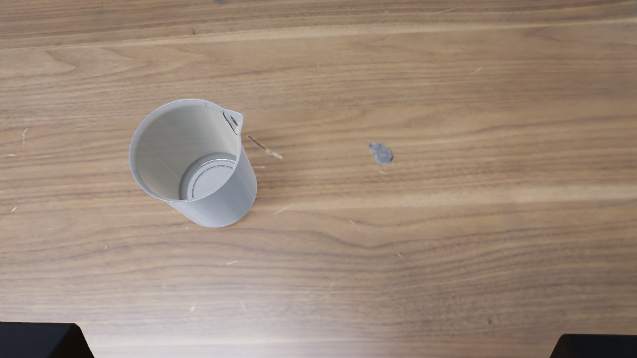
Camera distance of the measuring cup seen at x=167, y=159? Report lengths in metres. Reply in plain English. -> Its depth is about 0.364m.
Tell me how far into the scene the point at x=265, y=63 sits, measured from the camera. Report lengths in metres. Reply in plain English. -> Roughly 0.443m.
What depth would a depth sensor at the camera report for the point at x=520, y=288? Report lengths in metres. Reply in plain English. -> The camera is 0.364m from the point at x=520, y=288.
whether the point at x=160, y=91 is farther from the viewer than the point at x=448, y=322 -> yes
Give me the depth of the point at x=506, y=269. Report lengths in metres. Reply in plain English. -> I'd say 0.369m.
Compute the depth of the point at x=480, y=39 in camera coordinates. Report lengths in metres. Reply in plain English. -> Around 0.441m.
